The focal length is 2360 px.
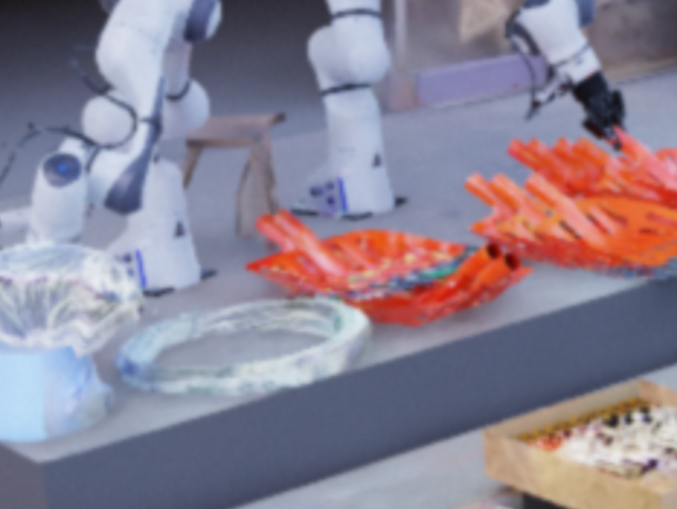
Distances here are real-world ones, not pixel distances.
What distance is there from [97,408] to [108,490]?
0.513 ft

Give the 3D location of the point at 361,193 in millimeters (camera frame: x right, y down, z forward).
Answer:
(49, -129, 4972)

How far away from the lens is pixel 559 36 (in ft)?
15.383

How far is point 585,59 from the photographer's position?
15.375ft

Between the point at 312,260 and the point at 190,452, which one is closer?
the point at 190,452

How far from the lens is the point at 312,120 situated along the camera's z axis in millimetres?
6025

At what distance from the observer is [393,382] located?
156.78 inches

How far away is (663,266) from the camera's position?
4352mm

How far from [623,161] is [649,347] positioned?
0.701 m

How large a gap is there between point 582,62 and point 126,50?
1.052 meters

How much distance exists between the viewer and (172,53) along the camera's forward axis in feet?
14.306

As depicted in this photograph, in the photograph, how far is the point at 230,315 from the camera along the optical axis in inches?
165.78

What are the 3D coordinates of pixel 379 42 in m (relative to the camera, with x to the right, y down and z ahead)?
(0.084, -0.437, 4.862)

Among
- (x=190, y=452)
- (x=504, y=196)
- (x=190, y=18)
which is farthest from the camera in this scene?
(x=504, y=196)

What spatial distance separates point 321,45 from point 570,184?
0.603 m

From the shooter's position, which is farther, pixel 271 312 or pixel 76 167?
pixel 271 312

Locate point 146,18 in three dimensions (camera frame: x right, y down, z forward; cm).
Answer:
(-33.2, -40.8, 408.9)

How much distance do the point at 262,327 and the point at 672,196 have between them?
94.4cm

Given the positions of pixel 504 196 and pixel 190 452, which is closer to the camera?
pixel 190 452

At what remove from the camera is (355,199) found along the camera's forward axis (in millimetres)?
4972

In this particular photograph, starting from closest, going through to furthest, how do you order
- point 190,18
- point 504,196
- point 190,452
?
1. point 190,452
2. point 190,18
3. point 504,196

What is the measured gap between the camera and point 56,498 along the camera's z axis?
11.943 feet

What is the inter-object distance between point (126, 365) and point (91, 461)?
33.7 centimetres
